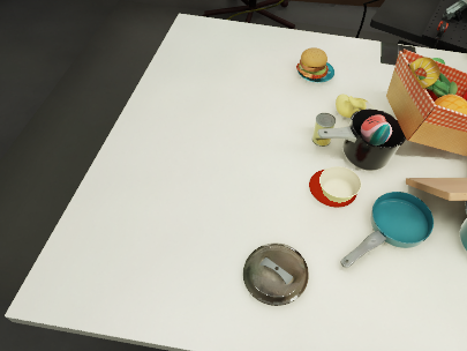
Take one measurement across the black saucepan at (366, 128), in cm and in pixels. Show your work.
Actual span ≈ 12.6 cm
Edge pixels: (345, 155), (382, 110)
Span in pixels = √((382 - 345)² + (155 - 110)²) = 58 px
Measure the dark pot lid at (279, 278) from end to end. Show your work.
Actual span ≈ 11.2 cm
Edge pixels: (253, 251), (298, 297)
Span in pixels = √((298 - 253)² + (297 - 251)²) = 64 px
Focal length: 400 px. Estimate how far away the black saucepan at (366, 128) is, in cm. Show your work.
Depth = focal length × actual span / span in pixels = 400 × 12.6 / 58 = 86.9 cm
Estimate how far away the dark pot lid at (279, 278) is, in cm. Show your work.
Depth = focal length × actual span / span in pixels = 400 × 11.2 / 64 = 70.0 cm
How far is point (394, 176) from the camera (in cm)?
84.6
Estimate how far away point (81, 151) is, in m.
1.82
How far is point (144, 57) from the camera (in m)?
2.28
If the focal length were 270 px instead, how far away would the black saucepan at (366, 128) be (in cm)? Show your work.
Depth = focal length × actual span / span in pixels = 270 × 12.6 / 58 = 58.7 cm
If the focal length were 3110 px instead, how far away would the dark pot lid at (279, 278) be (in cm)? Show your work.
Depth = focal length × actual span / span in pixels = 3110 × 11.2 / 64 = 544.2 cm
